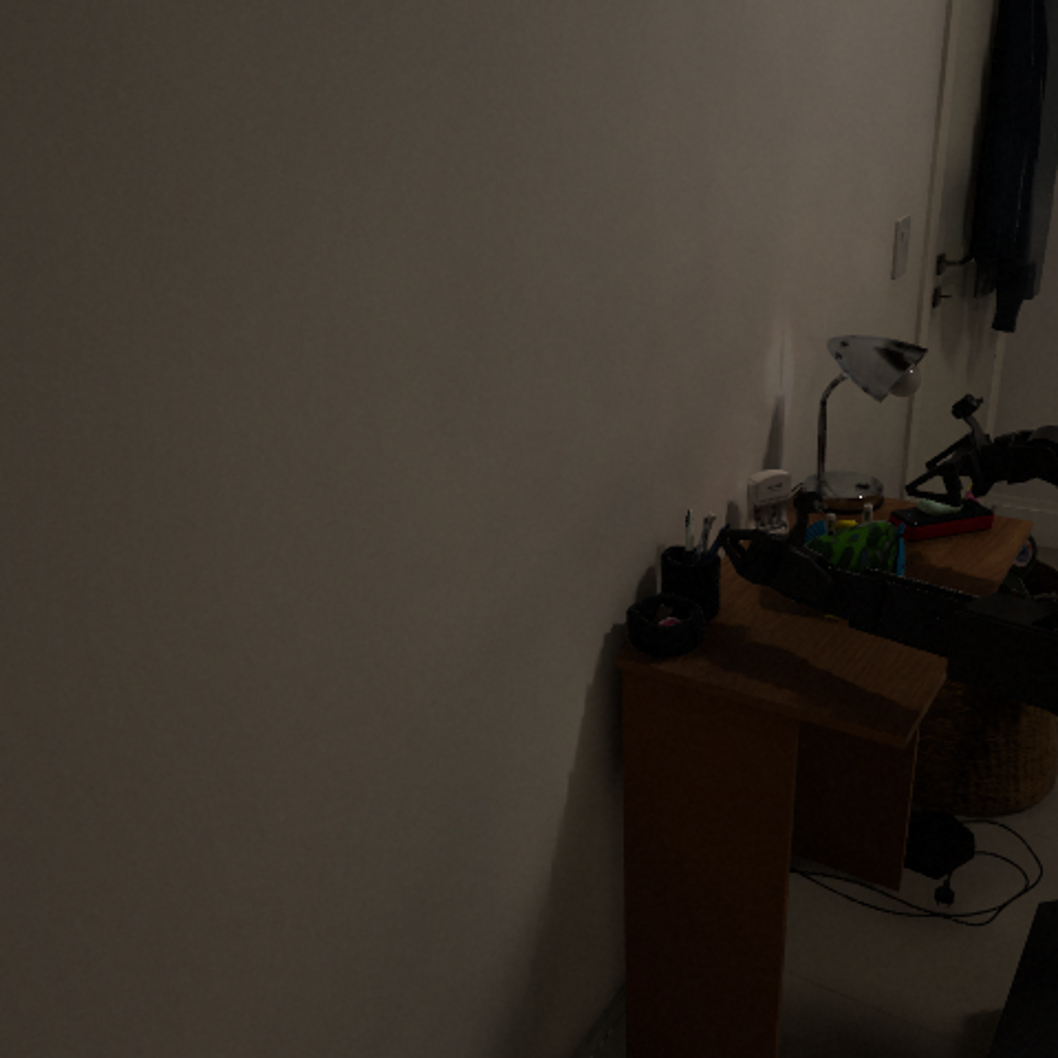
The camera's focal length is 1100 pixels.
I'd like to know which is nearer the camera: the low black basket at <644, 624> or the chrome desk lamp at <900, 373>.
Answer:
The low black basket.
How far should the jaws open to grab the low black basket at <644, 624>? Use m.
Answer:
0.10 m.
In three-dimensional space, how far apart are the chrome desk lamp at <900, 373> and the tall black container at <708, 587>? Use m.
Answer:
0.51 m.
